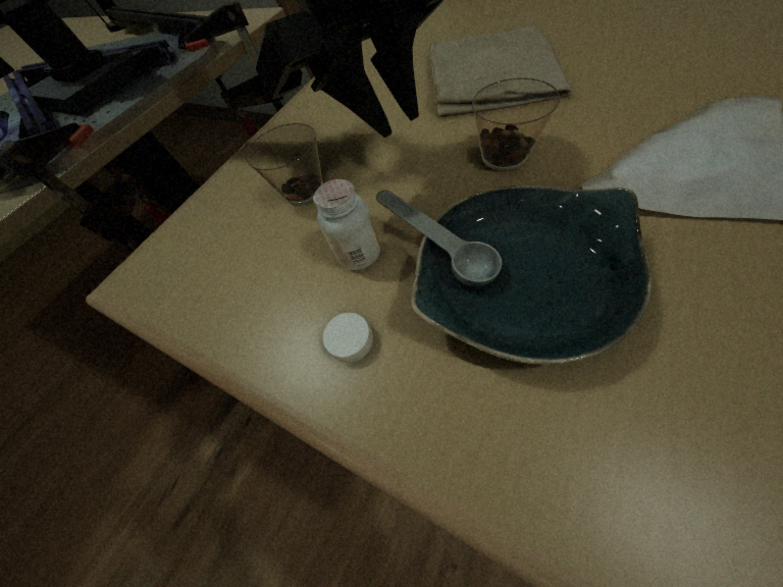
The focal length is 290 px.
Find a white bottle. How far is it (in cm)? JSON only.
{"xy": [340, 202], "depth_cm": 25.2}
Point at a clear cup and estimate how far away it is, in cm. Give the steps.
Position in the image: (271, 152)
Endpoints: (270, 184), (316, 135)
Size in pixels = √((316 - 270)² + (184 - 135)²) = 67 px
Real size ≈ 8.2 cm
Distance from the camera = focal length × real size / size in pixels = 290 × 8.2 / 67 = 35.5 cm
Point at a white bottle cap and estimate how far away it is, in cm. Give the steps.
Position in the image: (357, 334)
Endpoints: (330, 320), (365, 355)
Size in pixels = √((365 - 330)² + (355 - 320)²) = 49 px
Real size ≈ 4.7 cm
Distance from the camera = focal length × real size / size in pixels = 290 × 4.7 / 49 = 27.8 cm
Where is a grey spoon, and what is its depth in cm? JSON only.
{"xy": [469, 260], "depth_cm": 28.3}
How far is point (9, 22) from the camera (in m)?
0.377
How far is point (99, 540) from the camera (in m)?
0.925
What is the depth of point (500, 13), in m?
0.583
